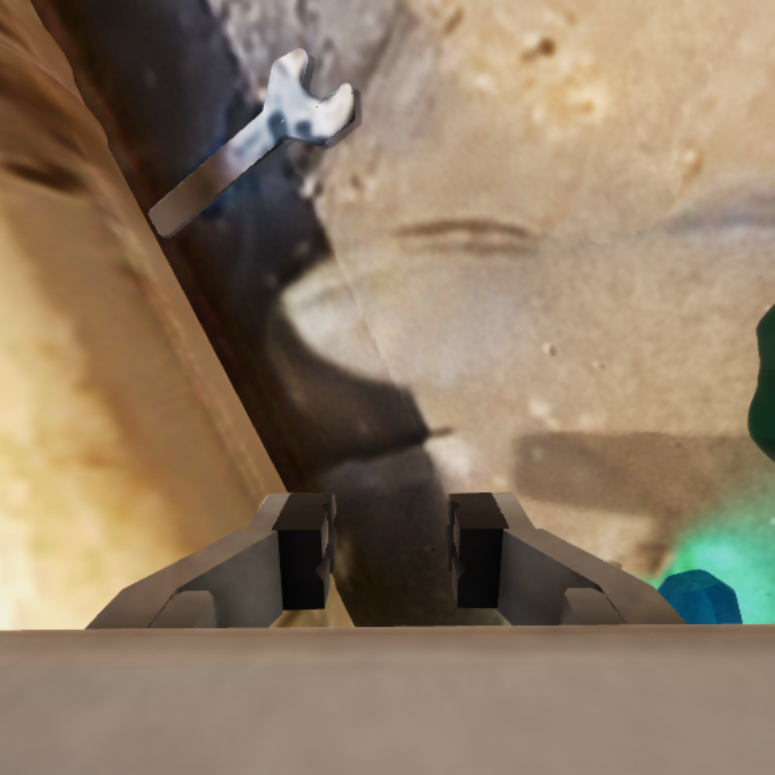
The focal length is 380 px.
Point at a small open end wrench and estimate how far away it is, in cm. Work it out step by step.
Location: (240, 158)
Opposite edges: (152, 221), (311, 94)
Size in pixels = √((311 - 152)² + (221 - 94)²) = 203 px
Real size ≈ 9.3 cm
Distance from the camera = focal length × real size / size in pixels = 380 × 9.3 / 203 = 17.4 cm
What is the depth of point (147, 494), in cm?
11.2
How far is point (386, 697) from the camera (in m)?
0.032
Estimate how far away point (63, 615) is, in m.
0.102
